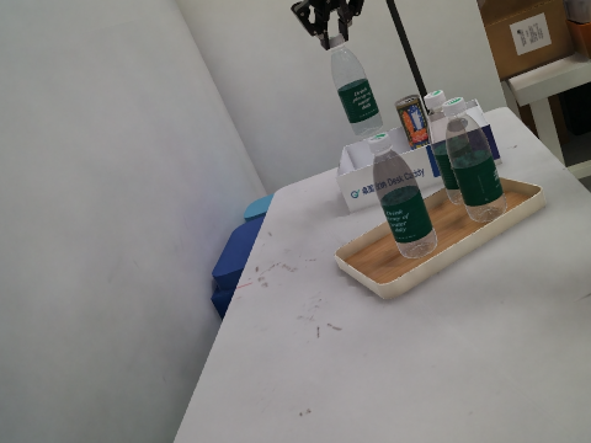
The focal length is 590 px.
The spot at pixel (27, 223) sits 82.9 cm from the camera.
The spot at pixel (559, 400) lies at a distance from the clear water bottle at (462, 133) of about 41.7 cm.
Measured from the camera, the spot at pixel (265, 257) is 112.7 cm away.
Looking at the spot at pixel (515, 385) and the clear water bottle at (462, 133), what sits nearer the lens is the spot at pixel (515, 385).
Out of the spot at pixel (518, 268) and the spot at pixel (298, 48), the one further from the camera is the spot at pixel (298, 48).
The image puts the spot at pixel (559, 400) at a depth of 52.4 cm.
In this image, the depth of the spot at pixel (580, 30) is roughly 162.7 cm.
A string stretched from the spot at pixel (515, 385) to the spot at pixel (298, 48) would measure 136.2 cm.
